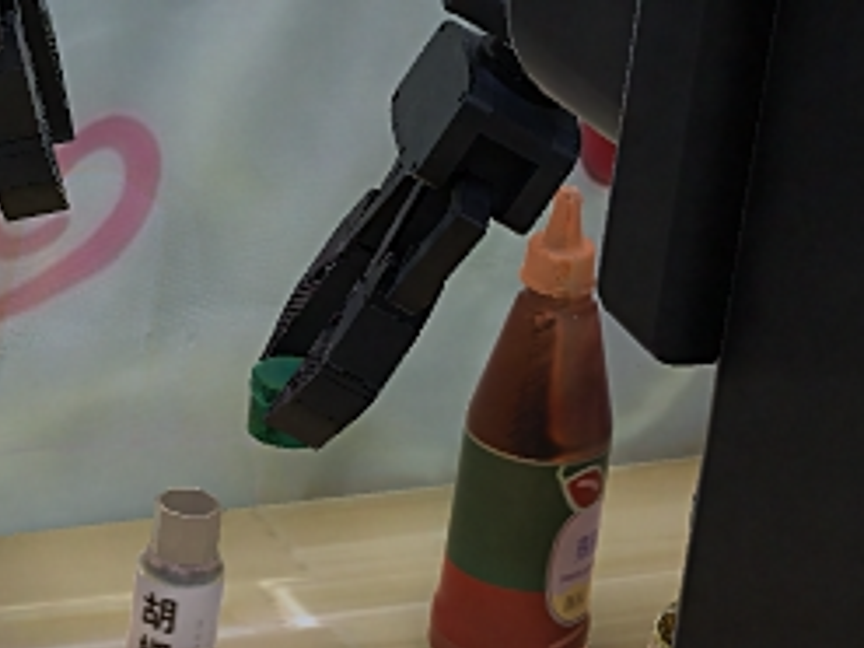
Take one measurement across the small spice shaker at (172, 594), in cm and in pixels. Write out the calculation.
Physical size ≈ 3.8 cm
Opposite edges: (132, 590), (223, 601)
Apparent size = sqrt((223 - 132)^2 + (601 - 590)^2) = 92 px
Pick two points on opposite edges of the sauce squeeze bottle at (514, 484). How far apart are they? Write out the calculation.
Physical size ≈ 6.3 cm
Opposite edges: (455, 478), (604, 495)
Apparent size = sqrt((604 - 455)^2 + (495 - 478)^2) = 150 px
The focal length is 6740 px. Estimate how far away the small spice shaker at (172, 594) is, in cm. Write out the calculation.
Distance = focal length * physical size / apparent size = 6740 * 3.8 / 92 = 278.4 cm
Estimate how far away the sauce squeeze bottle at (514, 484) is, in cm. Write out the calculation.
Distance = focal length * physical size / apparent size = 6740 * 6.3 / 150 = 283.1 cm
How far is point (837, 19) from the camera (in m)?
2.178
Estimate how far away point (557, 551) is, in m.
2.847
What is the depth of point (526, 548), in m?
2.844
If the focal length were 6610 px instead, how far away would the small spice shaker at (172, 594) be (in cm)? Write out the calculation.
Distance = focal length * physical size / apparent size = 6610 * 3.8 / 92 = 273.0 cm
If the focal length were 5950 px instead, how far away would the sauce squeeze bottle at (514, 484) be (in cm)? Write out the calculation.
Distance = focal length * physical size / apparent size = 5950 * 6.3 / 150 = 249.9 cm
